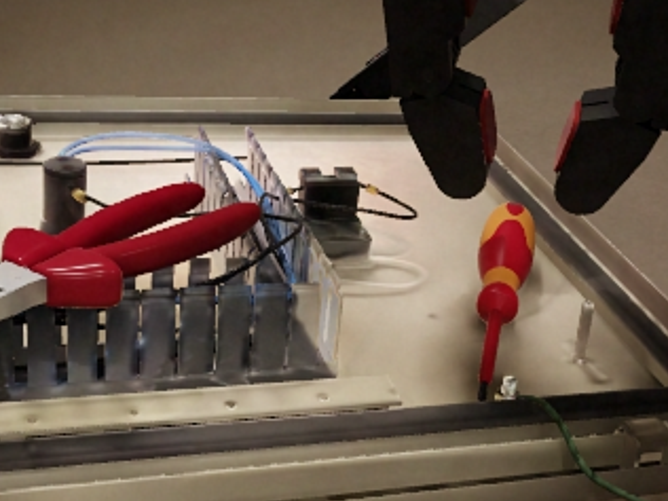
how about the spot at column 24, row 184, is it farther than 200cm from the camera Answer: no
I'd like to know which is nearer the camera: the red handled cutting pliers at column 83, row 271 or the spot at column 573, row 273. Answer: red handled cutting pliers at column 83, row 271
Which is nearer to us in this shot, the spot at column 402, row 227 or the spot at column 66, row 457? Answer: spot at column 66, row 457
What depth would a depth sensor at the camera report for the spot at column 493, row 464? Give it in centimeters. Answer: 47.1
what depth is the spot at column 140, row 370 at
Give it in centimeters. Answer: 49.4
